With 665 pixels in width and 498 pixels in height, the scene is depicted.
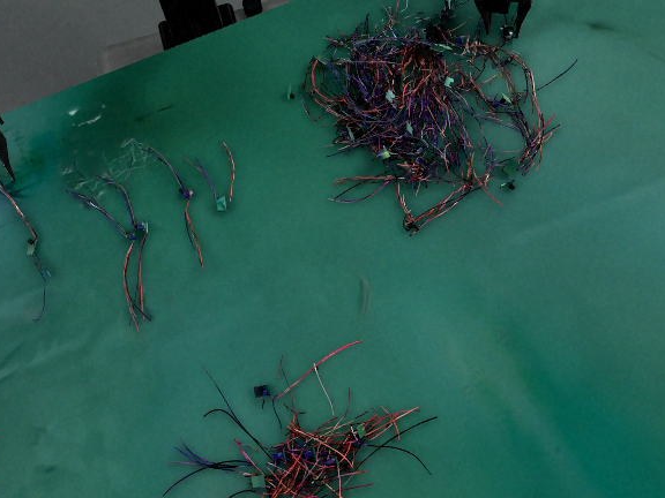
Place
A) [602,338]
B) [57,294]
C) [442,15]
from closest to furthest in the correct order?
1. [602,338]
2. [57,294]
3. [442,15]

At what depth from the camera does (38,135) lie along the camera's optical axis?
220.9 centimetres

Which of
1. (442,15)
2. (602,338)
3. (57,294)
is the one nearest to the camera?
(602,338)

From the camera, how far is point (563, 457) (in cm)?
181.2

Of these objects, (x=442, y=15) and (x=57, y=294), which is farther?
(x=442, y=15)

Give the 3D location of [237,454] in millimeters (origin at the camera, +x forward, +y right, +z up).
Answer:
(1878, -131, -283)

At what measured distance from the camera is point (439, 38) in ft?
7.22

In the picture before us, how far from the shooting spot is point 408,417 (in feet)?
6.14

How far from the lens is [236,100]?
219.1 cm

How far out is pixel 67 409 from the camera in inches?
76.73

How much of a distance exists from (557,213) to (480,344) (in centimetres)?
24.0

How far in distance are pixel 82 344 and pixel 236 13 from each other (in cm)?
113.3

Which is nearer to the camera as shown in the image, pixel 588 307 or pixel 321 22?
pixel 588 307

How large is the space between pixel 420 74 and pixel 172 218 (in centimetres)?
45.6

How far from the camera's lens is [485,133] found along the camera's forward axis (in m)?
2.09

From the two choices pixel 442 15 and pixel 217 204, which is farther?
pixel 442 15

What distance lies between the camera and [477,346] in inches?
75.27

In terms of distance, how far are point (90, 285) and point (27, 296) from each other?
9.8cm

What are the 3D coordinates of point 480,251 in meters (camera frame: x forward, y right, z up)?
(1.989, 0.217, -0.004)

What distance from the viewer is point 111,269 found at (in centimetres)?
206.0

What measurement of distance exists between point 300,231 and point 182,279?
0.19 metres

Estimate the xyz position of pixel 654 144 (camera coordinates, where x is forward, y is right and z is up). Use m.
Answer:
(2.042, 0.483, 0.157)

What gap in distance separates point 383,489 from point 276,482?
147mm
